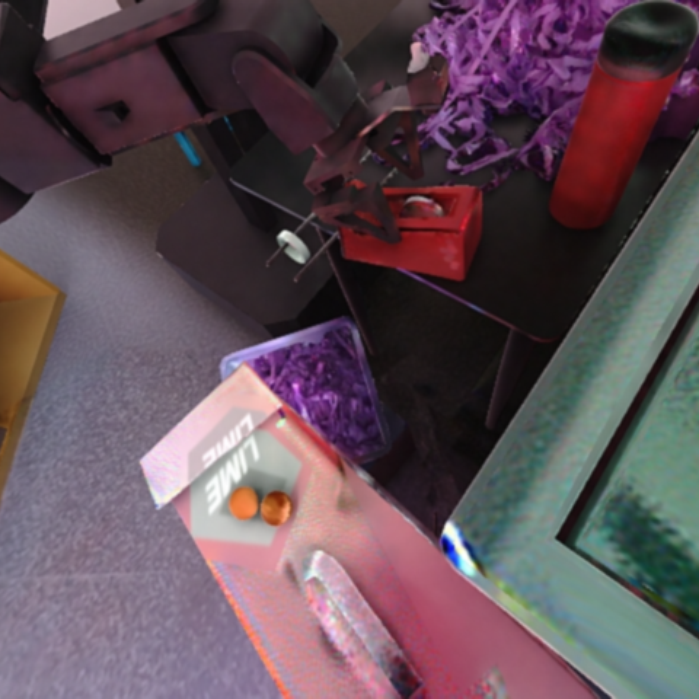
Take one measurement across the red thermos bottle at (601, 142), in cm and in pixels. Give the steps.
Physical size ≈ 14.9 cm
Edge pixels: (563, 225), (630, 81)
Size in pixels = sqrt((630 - 563)^2 + (225 - 81)^2) = 159 px
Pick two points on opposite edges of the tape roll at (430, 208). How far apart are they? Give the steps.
Physical size ≈ 3.8 cm
Edge pixels: (401, 207), (441, 207)
Size in pixels = 441 - 401 = 40 px
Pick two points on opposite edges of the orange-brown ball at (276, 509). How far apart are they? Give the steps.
Physical size ≈ 2.2 cm
Edge pixels: (276, 491), (276, 526)
Size in pixels = 526 - 491 = 35 px
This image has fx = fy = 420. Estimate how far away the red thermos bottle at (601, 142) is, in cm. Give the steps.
Depth = focal length * physical size / size in pixels = 420 * 14.9 / 159 = 39.4 cm
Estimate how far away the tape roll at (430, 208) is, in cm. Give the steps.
Depth = focal length * physical size / size in pixels = 420 * 3.8 / 40 = 39.9 cm
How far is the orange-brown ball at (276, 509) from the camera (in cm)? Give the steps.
Depth = focal length * physical size / size in pixels = 420 * 2.2 / 35 = 26.4 cm
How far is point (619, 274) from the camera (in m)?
0.231
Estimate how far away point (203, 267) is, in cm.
120.3
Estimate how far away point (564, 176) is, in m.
0.407
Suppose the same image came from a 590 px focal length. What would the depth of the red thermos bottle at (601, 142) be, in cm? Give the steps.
Depth = focal length * physical size / size in pixels = 590 * 14.9 / 159 = 55.3 cm
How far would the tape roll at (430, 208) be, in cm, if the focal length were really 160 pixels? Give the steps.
Depth = focal length * physical size / size in pixels = 160 * 3.8 / 40 = 15.2 cm
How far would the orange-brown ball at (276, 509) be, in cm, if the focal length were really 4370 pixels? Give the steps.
Depth = focal length * physical size / size in pixels = 4370 * 2.2 / 35 = 274.7 cm
